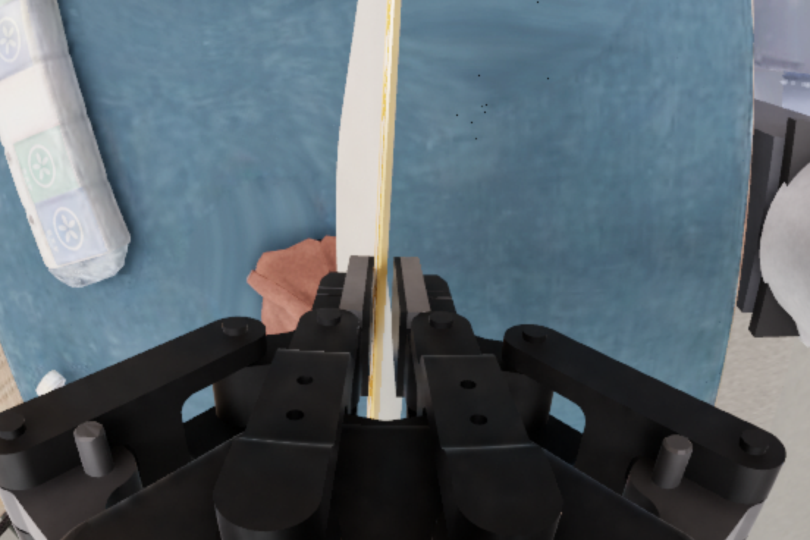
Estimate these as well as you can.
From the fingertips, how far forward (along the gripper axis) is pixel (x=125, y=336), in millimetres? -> Measured along the approach axis, the fingertips are short of pixel (x=125, y=336) by 300 millimeters.
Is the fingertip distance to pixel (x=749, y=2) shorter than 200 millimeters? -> No
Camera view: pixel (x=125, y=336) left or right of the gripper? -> The lateral correction needed for pixel (x=125, y=336) is to the left.
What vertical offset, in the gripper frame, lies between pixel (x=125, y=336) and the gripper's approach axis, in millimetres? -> Looking through the wrist camera, the vertical separation between the gripper's forward line and pixel (x=125, y=336) is 181 millimeters down.
